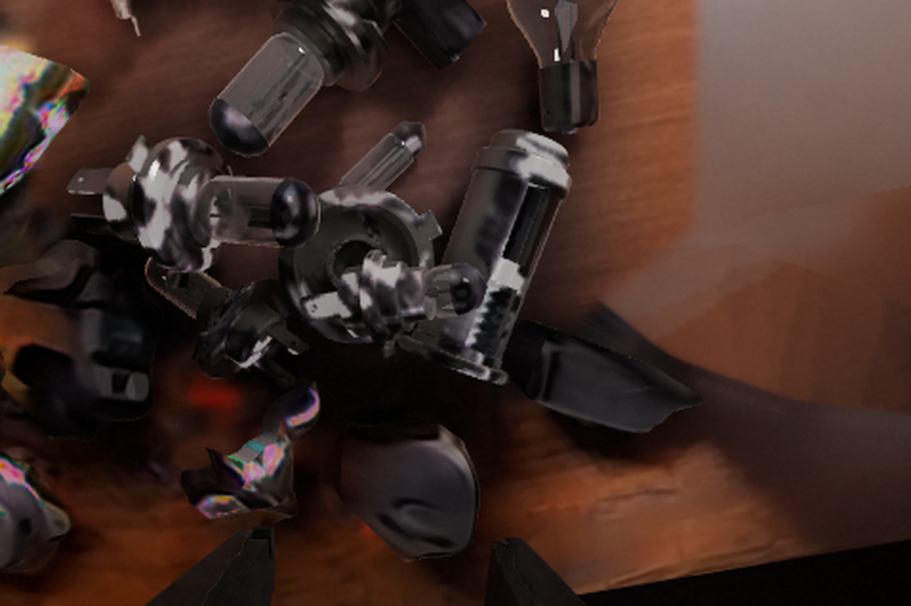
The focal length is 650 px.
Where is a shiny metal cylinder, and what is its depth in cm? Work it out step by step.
Pixel: (492, 235)
Edge pixels: (451, 367), (529, 131)
Size in the image = sqrt((529 - 451)^2 + (367 - 131)^2) = 249 px
Actual size: about 6.2 cm
Distance = focal length * actual size / size in the image = 650 * 6.2 / 249 = 16.2 cm
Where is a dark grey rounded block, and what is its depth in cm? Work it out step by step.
Pixel: (395, 484)
Edge pixels: (395, 419), (415, 560)
Size in the image = sqrt((415 - 395)^2 + (560 - 419)^2) = 142 px
Actual size: about 3.8 cm
Distance = focal length * actual size / size in the image = 650 * 3.8 / 142 = 17.4 cm
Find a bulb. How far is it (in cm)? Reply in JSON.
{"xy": [324, 39], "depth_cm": 15.2}
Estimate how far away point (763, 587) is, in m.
0.969
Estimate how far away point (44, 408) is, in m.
0.168
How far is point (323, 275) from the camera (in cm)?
17.4
